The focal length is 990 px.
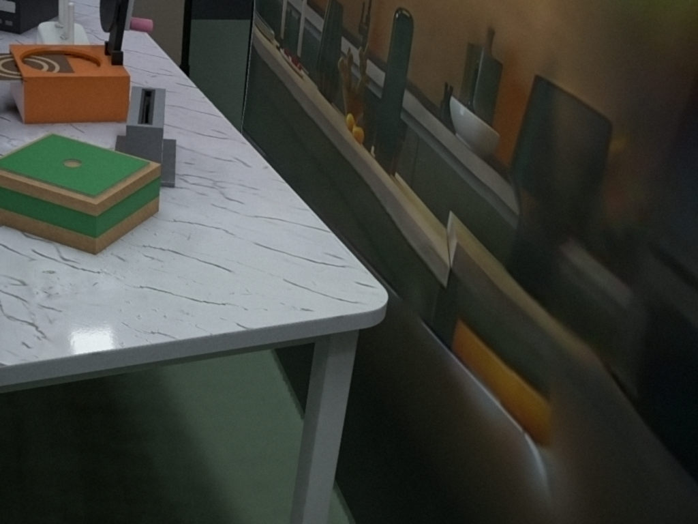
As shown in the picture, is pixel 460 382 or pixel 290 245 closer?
pixel 290 245

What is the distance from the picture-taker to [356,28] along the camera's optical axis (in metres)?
1.738

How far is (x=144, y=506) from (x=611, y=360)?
108.8 centimetres

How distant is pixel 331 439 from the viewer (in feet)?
4.290

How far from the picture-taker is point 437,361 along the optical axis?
1.485m

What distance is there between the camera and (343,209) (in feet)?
6.031

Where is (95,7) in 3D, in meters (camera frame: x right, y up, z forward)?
(-0.551, 0.551, 2.144)

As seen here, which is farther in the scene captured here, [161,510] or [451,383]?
[161,510]

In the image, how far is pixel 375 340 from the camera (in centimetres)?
171.8

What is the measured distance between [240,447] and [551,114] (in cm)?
113.8

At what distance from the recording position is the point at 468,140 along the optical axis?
4.465 feet

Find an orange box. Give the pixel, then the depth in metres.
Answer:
(107, 83), 1.552 metres

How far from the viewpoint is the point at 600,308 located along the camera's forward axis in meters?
1.086

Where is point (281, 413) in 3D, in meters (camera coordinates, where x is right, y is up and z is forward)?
(-0.147, -0.331, 2.159)

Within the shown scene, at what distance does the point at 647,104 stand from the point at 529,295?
0.314m

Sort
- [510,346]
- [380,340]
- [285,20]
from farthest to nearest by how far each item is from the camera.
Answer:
[285,20]
[380,340]
[510,346]

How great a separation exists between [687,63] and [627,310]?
26.2 centimetres

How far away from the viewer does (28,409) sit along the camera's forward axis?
80.88 inches
